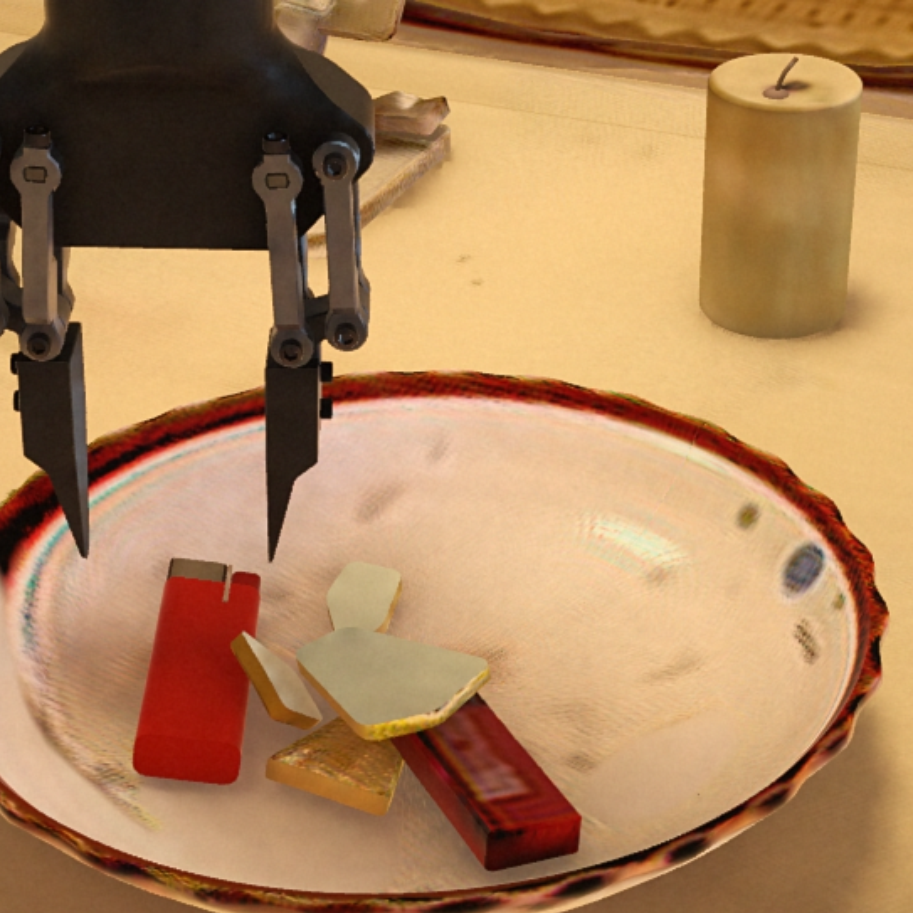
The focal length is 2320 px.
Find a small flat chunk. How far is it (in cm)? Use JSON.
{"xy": [352, 589], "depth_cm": 60.9}
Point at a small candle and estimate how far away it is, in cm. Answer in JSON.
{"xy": [759, 249], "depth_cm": 75.9}
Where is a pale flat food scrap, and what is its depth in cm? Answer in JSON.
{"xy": [370, 673], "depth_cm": 55.3}
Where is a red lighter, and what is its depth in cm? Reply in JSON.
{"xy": [182, 732], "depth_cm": 54.0}
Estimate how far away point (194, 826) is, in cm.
53.3
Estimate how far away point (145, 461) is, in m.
0.633
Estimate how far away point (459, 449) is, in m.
0.657
